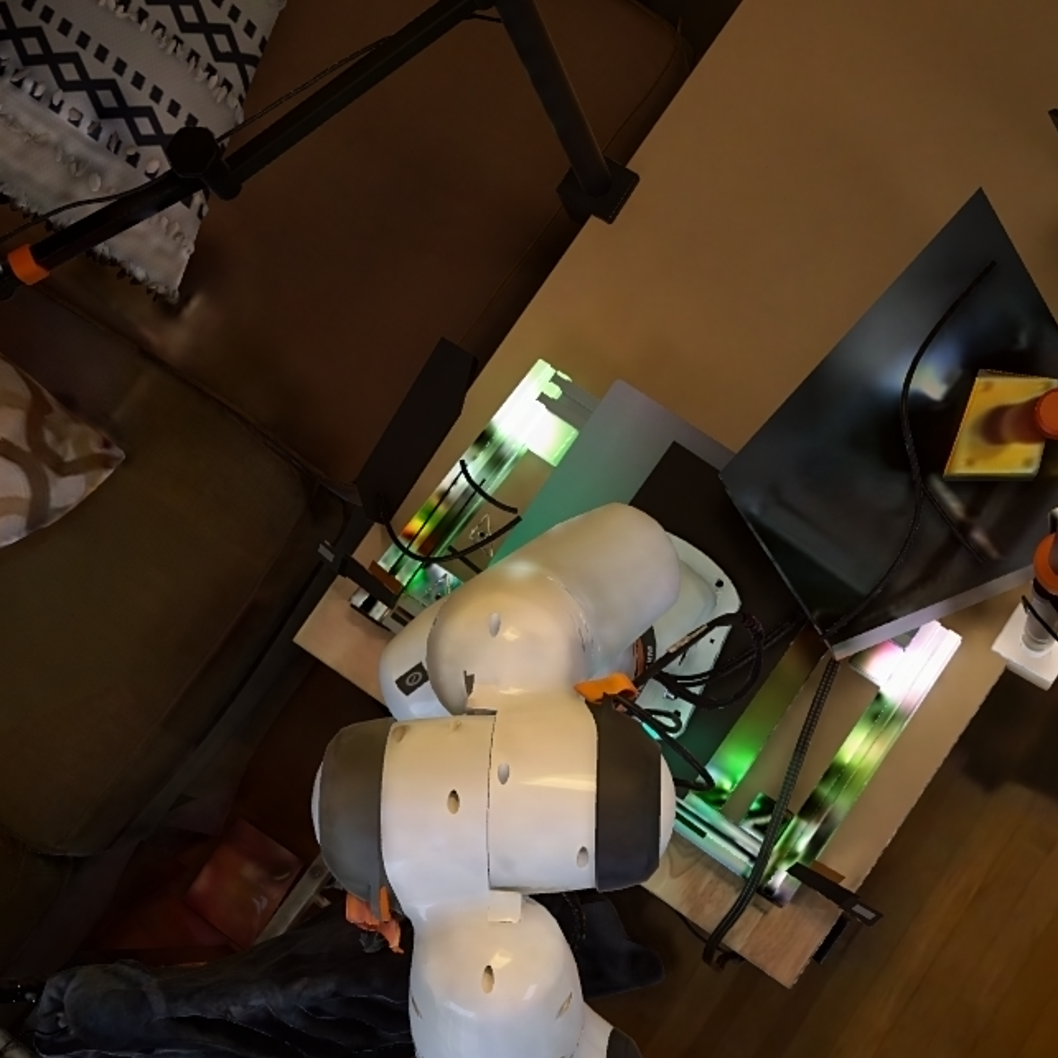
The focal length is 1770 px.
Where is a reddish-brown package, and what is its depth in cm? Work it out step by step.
Pixel: (244, 869)
Endpoints: (214, 925), (273, 840)
Size in pixels = sqrt((273 - 214)^2 + (925 - 840)^2) = 103 px
True size ≈ 14.5 cm
Depth = focal length * true size / size in pixels = 1770 * 14.5 / 103 = 249.2 cm
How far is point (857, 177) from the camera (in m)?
1.831
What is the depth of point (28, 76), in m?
1.987
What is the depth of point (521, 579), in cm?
115.4
